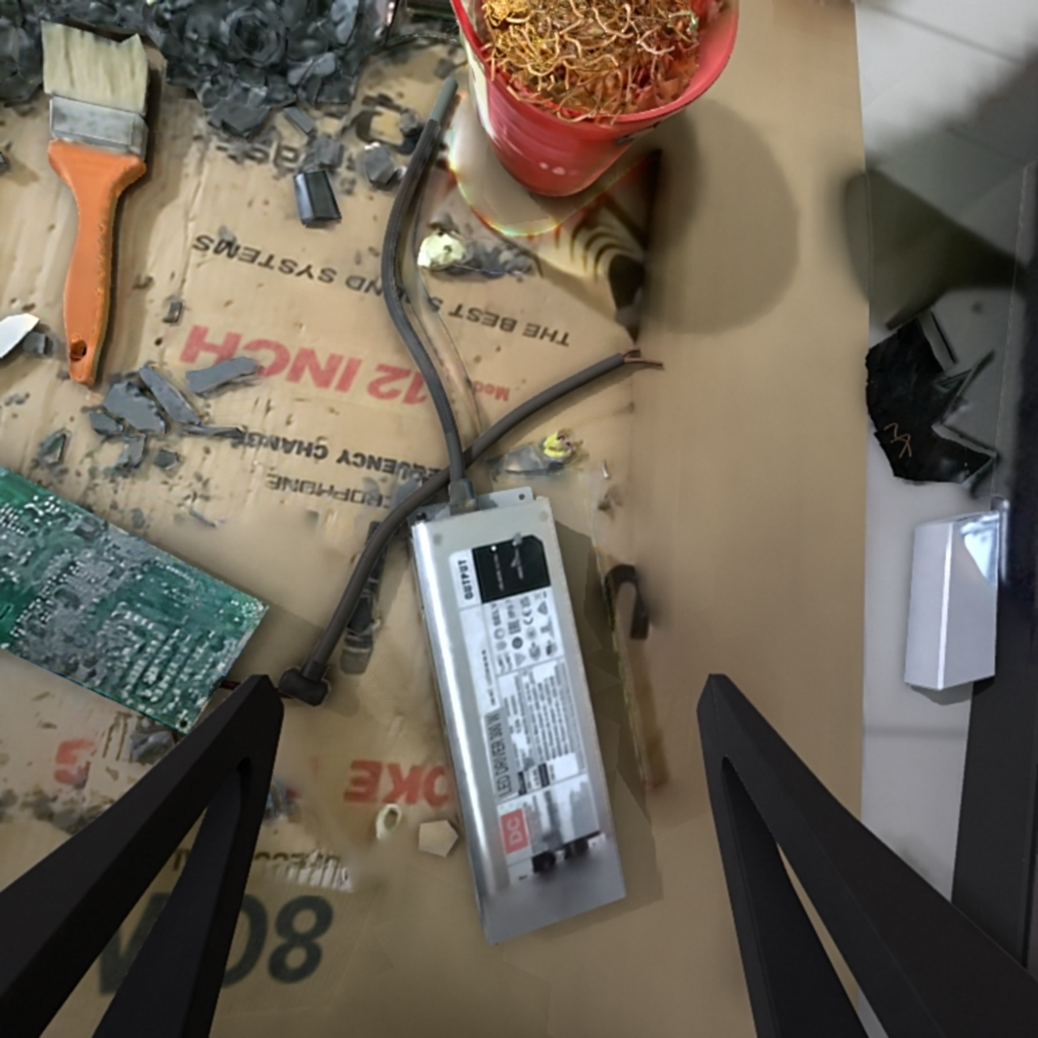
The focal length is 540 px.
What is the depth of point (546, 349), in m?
0.359
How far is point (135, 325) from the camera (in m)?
0.304
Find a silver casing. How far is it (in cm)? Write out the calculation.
Location: (967, 611)
Opposite edges: (948, 689), (955, 516)
Span in pixels = sqrt((955 - 948)^2 + (689 - 516)^2) = 173 px
Physical span ≈ 12.1 cm
Distance from the camera = focal length * physical span / span in pixels = 540 * 12.1 / 173 = 37.8 cm
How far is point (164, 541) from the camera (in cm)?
29.5
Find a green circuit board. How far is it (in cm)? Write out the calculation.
Location: (165, 645)
Opposite edges: (61, 676), (135, 536)
Span in pixels = sqrt((135 - 61)^2 + (676 - 536)^2) = 158 px
Physical span ≈ 7.2 cm
Distance from the camera = focal length * physical span / span in pixels = 540 * 7.2 / 158 = 24.6 cm
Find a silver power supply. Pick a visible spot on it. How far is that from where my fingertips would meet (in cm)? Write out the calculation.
Where the fingertips would meet: pixel (489, 689), depth ≈ 11.4 cm
Silver power supply: pixel (550, 829), depth ≈ 29.0 cm
Ahead = object depth - fingertip depth = 29.0 - 11.4 = 17.6 cm
Right of the fingertips ≈ 2.3 cm
Down from the fingertips ≈ 13.0 cm
Total distance = sqrt(ahead^2 + right^2 + down^2) = sqrt(17.6^2 + 2.3^2 + 13.0^2) = 22.0 cm
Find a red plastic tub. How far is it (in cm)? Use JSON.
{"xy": [560, 164], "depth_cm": 32.6}
